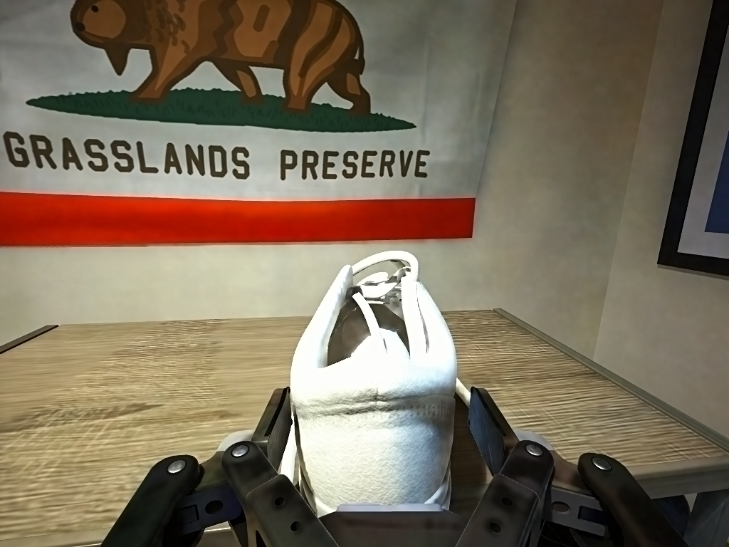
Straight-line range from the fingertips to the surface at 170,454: fifteen centimetres.
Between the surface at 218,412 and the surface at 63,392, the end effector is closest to the surface at 218,412.
